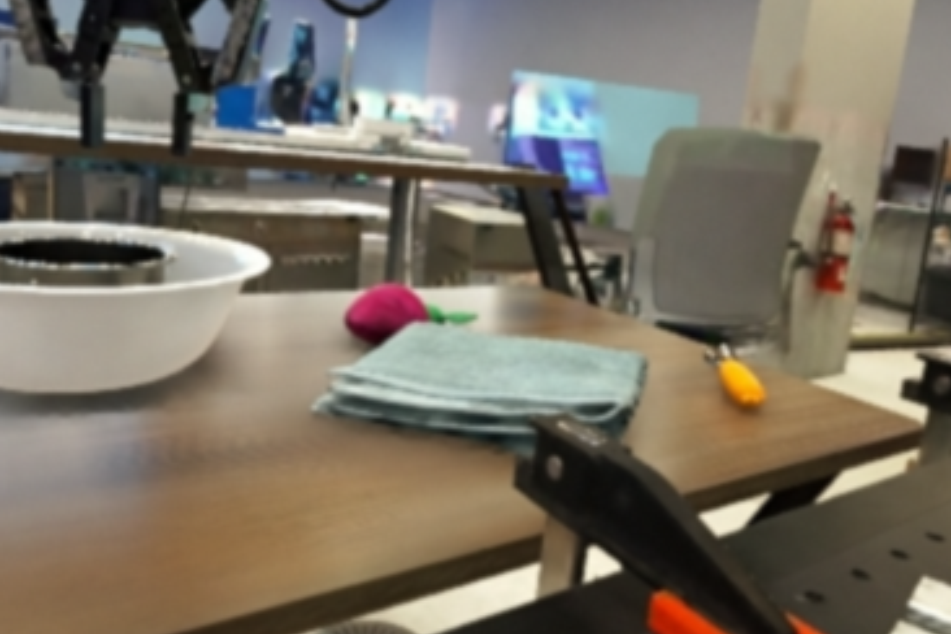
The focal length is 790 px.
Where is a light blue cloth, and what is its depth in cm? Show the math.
Location: (419, 378)
Opposite edges: (340, 368), (633, 410)
Apparent size = sqrt((633 - 340)**2 + (410 - 368)**2) = 296 px
Physical size ~ 16.8 cm
Depth = focal length * physical size / apparent size = 790 * 16.8 / 296 = 44.8 cm
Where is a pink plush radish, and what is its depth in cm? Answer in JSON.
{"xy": [393, 310], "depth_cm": 57.3}
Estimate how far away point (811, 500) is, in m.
0.61
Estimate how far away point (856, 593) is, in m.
0.23
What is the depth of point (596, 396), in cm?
42.3
